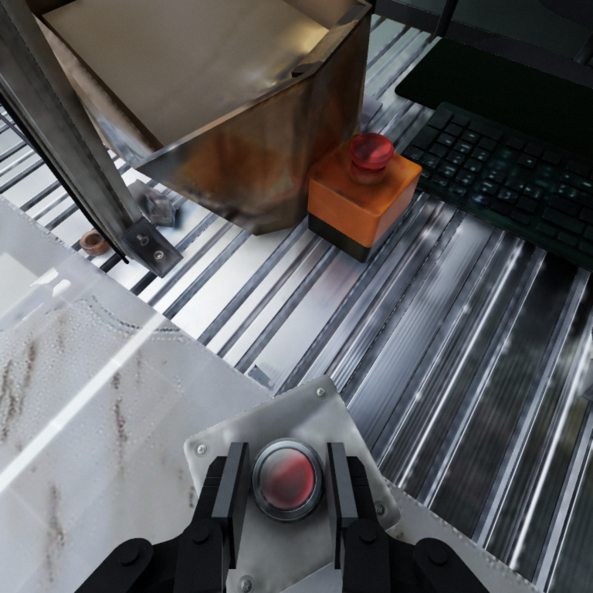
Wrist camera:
Query: I want to know how far the orange stop button box near 366,193 is from the point at 440,415. [cm] Roughly is fine.
Result: It's about 18 cm.
Query: Please report the distance between the lens and the orange stop button box near 366,193. [cm] Roughly is fine.
Result: Maybe 29 cm.
Query: Which one's further back, the point at 392,283 or the point at 173,565?
Result: The point at 392,283 is deeper.
Query: Now determine: the point at 387,126 or the point at 428,395, which is farther from the camera?
Result: The farther one is the point at 387,126.
